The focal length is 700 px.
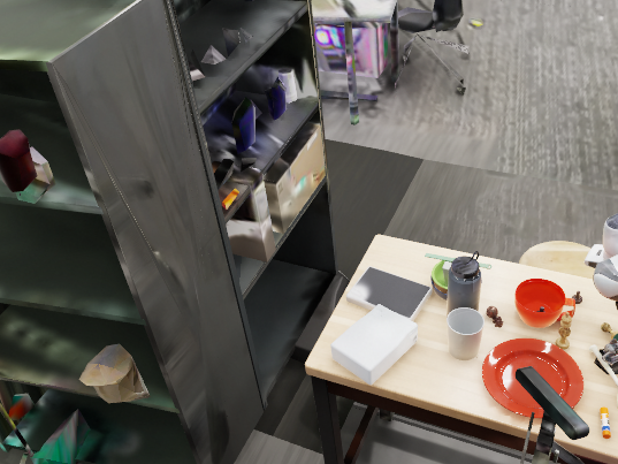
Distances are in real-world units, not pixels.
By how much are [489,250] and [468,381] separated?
6.280 feet

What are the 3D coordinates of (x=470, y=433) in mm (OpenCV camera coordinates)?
(432, 540, 1860)

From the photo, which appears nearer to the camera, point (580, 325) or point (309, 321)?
point (580, 325)

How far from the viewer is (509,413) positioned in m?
1.77

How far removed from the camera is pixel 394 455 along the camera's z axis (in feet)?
9.22

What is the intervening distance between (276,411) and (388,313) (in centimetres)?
122.6

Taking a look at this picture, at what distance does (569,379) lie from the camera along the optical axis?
1.81 metres

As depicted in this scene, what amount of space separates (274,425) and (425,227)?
1463 mm

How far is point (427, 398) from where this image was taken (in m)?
1.83

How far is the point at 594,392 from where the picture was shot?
1790 millimetres

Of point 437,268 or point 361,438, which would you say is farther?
point 361,438

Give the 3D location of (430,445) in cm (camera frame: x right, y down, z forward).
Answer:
(49.8, 86.8, 282.8)

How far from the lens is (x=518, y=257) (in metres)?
3.61

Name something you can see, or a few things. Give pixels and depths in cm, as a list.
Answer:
- red container [538,295]: 203.7 cm
- light grey cup [463,331]: 195.2 cm

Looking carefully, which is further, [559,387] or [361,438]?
[361,438]

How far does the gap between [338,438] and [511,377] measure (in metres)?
0.64

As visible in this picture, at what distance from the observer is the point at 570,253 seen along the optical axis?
8.625 feet

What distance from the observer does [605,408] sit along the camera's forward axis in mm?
1727
